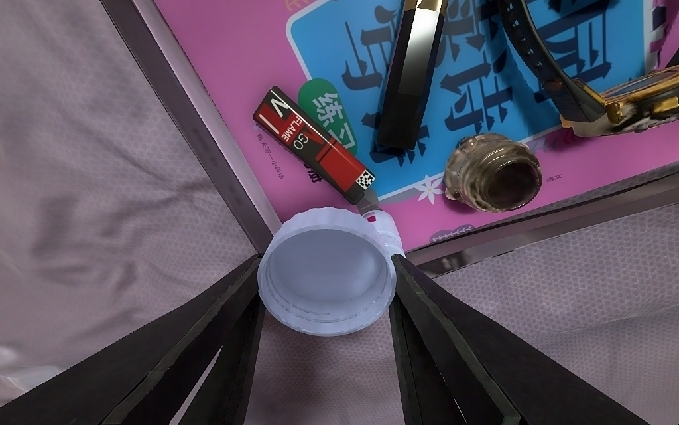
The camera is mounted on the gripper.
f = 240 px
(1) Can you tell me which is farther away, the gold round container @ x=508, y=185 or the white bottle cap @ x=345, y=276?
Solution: gold round container
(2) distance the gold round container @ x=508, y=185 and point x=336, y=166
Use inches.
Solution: 4.1
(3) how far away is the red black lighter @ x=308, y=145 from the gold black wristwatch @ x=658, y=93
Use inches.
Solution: 6.3
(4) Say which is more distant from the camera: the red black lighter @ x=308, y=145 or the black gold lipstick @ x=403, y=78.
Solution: red black lighter
